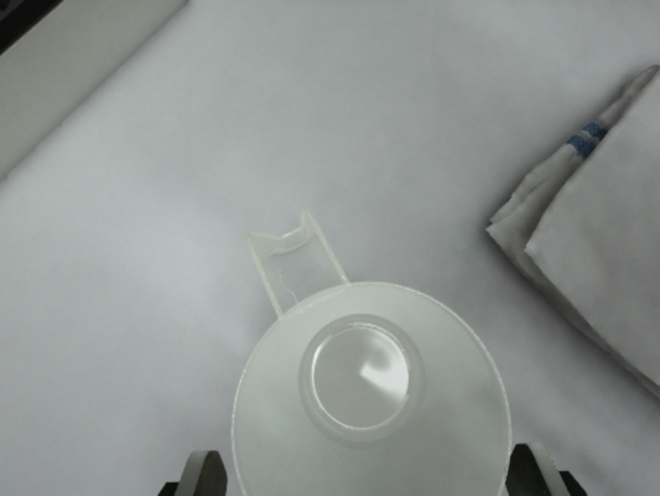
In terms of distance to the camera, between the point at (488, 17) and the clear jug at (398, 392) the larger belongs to the point at (488, 17).
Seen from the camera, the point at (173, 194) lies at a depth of 21.2 cm.
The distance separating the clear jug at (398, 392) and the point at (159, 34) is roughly 27.4 cm.
